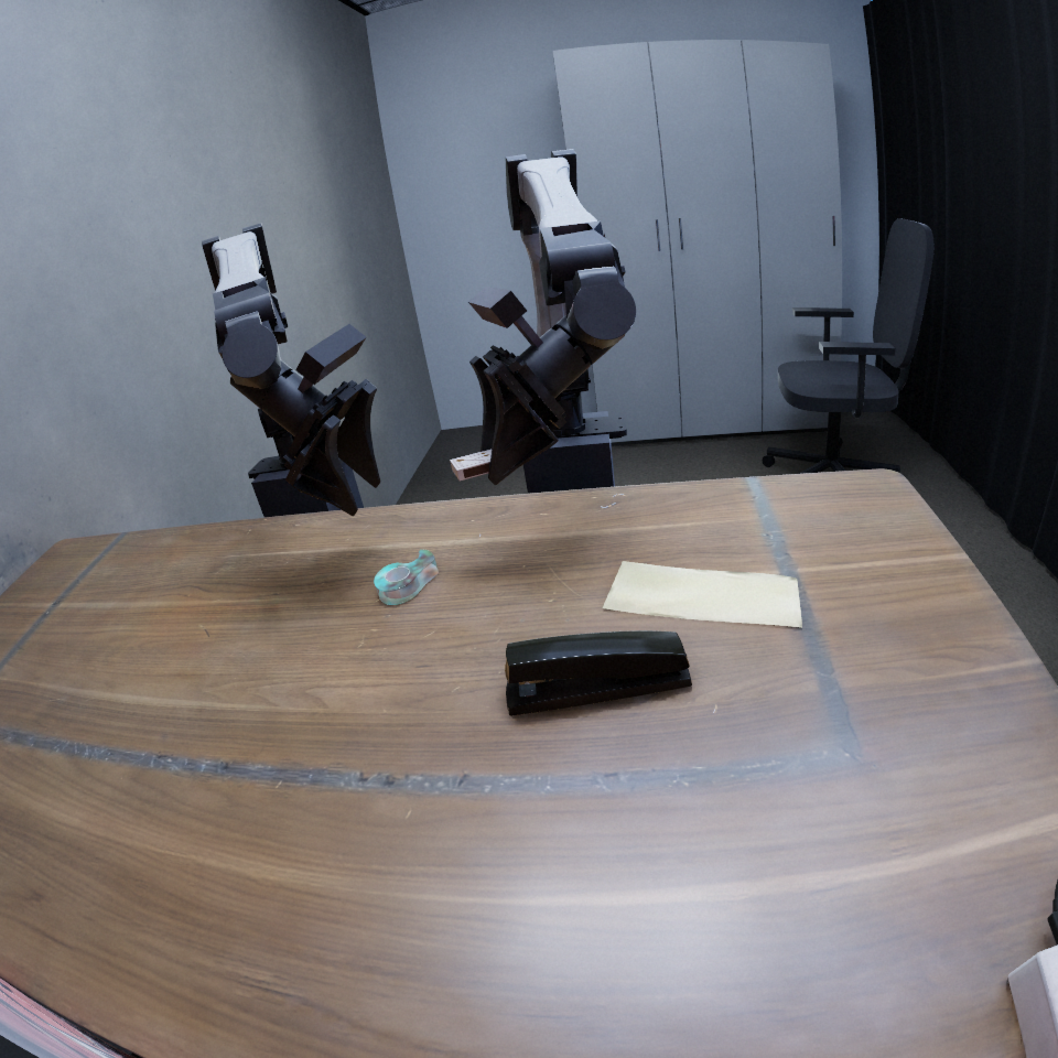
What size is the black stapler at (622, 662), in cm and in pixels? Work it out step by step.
Actual size ~ 14.5 cm
Opposite edges: (507, 679), (686, 654)
Size in pixels = sqrt((686 - 507)**2 + (679 - 654)**2) = 181 px
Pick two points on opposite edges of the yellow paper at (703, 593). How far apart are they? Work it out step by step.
Actual size ~ 19.1 cm
Opposite edges: (611, 586), (800, 602)
Size in pixels = sqrt((800 - 611)**2 + (602 - 586)**2) = 190 px
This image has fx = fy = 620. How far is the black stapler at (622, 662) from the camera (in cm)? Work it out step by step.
Depth = focal length * actual size / size in pixels = 620 * 14.5 / 181 = 49.7 cm
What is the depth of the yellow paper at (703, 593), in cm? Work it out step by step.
Depth = focal length * actual size / size in pixels = 620 * 19.1 / 190 = 62.3 cm
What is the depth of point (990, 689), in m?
0.43
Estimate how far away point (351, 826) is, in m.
0.41
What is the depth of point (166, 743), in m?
0.49
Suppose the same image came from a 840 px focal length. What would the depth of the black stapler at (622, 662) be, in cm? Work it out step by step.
Depth = focal length * actual size / size in pixels = 840 * 14.5 / 181 = 67.3 cm
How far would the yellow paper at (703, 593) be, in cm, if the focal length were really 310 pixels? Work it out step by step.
Depth = focal length * actual size / size in pixels = 310 * 19.1 / 190 = 31.2 cm
